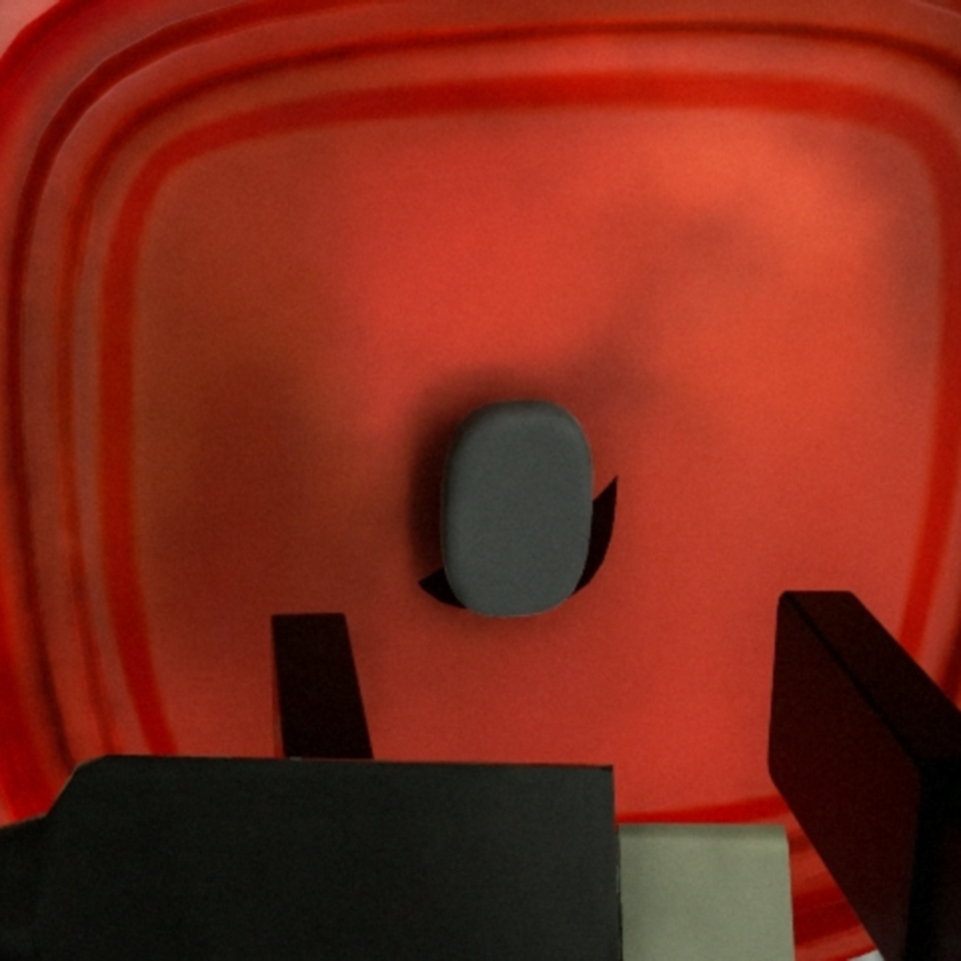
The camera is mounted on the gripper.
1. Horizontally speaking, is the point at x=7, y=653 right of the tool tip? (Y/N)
N.
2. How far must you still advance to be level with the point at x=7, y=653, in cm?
5
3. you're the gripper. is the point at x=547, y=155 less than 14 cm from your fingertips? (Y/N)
Y.
